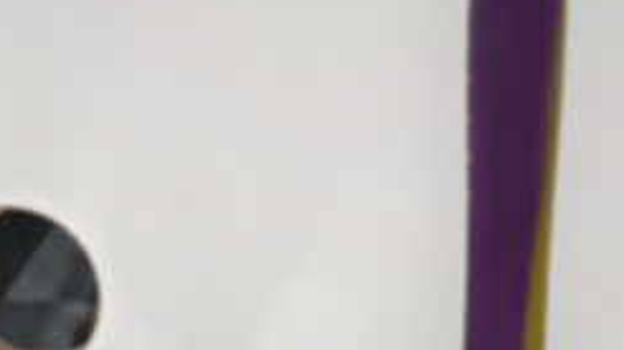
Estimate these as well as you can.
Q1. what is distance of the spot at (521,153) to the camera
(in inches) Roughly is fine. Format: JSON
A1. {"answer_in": 4}

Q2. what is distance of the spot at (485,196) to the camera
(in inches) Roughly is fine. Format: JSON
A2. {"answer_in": 4}

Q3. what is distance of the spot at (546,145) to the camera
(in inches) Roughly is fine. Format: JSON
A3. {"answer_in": 4}

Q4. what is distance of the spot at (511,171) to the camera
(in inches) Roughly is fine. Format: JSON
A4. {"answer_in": 4}

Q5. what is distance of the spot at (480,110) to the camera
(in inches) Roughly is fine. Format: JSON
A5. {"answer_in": 4}

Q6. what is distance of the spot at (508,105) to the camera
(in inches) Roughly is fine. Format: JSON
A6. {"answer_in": 4}

